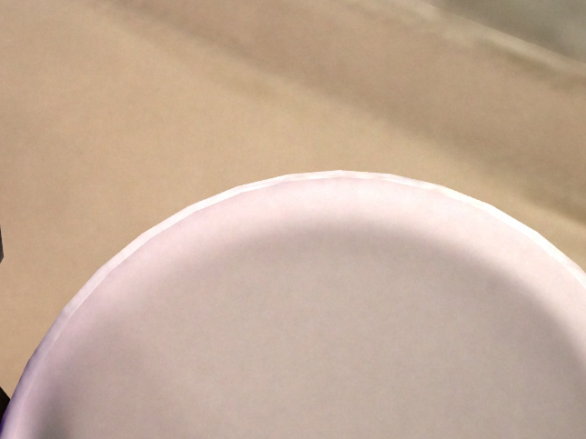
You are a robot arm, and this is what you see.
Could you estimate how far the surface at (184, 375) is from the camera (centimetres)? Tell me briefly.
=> It's 9.2 centimeters away.
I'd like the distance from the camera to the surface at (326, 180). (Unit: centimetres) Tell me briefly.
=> Approximately 10.2 centimeters.
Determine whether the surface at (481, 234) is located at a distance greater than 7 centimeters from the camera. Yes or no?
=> yes
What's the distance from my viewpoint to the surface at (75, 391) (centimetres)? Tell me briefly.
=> Somewhere near 9.2 centimeters.
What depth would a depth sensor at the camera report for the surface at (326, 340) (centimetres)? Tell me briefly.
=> The depth is 9.4 centimeters.
